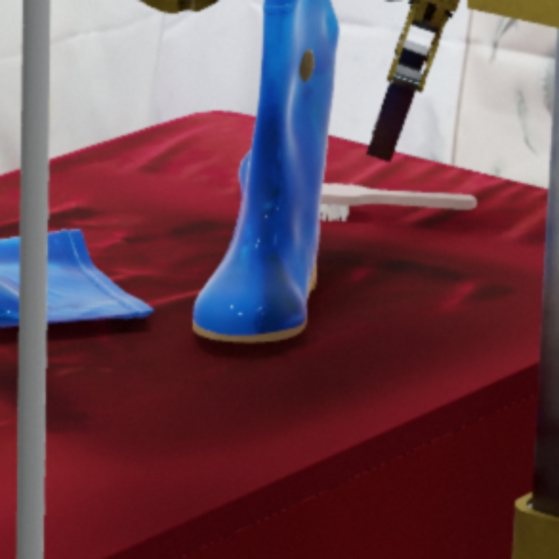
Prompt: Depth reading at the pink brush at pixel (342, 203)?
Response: approximately 3.53 meters

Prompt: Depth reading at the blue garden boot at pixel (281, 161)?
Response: approximately 3.28 meters

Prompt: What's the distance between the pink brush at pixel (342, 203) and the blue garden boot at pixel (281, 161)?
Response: approximately 0.26 meters

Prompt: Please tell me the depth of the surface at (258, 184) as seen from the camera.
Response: approximately 3.28 meters

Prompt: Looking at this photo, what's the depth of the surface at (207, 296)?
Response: approximately 3.22 meters

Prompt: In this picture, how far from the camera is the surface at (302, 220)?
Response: approximately 3.31 meters

